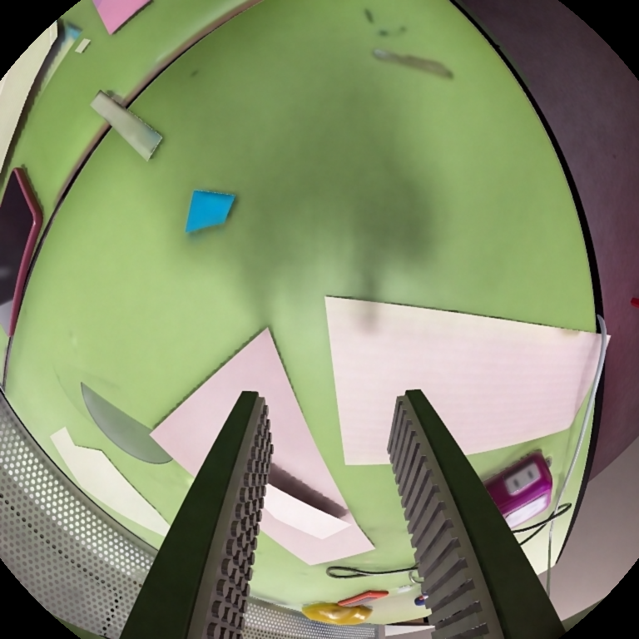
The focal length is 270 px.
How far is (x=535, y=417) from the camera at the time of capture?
13.9cm

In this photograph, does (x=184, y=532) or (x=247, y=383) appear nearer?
(x=184, y=532)

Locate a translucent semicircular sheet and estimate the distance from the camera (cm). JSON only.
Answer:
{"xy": [132, 434], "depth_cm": 16.4}

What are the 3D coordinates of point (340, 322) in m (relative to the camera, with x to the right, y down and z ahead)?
(0.009, 0.001, 0.119)

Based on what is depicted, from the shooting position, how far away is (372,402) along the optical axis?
0.445 feet

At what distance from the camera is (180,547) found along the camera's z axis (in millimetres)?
29

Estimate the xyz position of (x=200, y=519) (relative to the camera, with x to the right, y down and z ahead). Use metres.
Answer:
(-0.020, 0.034, 0.035)

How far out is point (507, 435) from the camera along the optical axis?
0.144 m

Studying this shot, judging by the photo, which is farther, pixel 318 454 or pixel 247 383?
pixel 318 454

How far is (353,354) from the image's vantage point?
125 mm

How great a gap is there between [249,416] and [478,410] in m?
0.135

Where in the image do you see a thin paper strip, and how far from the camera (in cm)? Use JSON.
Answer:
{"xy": [148, 137], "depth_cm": 9.1}

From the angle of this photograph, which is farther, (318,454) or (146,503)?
(146,503)

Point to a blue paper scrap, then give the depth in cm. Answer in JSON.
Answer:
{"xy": [216, 210], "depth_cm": 10.2}

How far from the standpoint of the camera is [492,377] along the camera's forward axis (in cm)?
12.7

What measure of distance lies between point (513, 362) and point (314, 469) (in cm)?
13.7

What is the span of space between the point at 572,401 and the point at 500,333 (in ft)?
0.358

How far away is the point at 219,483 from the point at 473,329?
0.121m

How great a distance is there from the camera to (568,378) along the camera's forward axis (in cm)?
12.7

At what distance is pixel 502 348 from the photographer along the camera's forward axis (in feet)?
0.394
